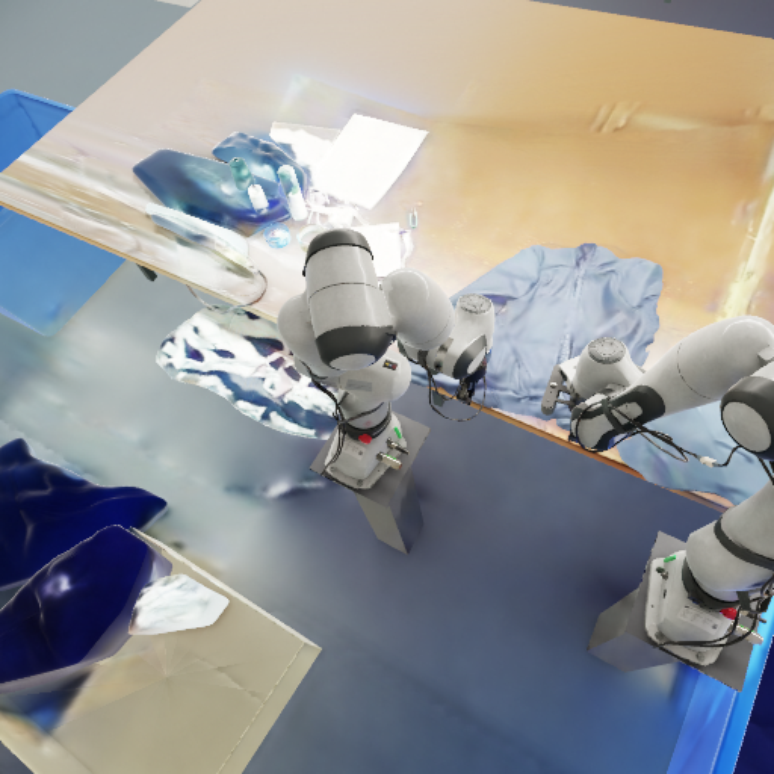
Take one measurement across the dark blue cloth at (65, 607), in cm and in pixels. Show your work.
Real size ≈ 39.5 cm
Edge pixels: (34, 576), (113, 655)
Apparent size = sqrt((113 - 34)^2 + (655 - 576)^2) = 112 px
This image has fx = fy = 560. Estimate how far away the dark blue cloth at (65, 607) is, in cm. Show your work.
Depth = focal length * real size / apparent size = 560 * 39.5 / 112 = 197.5 cm
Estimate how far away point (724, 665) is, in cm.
111.6
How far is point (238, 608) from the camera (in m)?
2.070
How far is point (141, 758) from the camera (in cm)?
187.1
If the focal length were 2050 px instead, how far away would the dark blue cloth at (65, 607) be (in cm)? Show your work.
Depth = focal length * real size / apparent size = 2050 * 39.5 / 112 = 723.0 cm
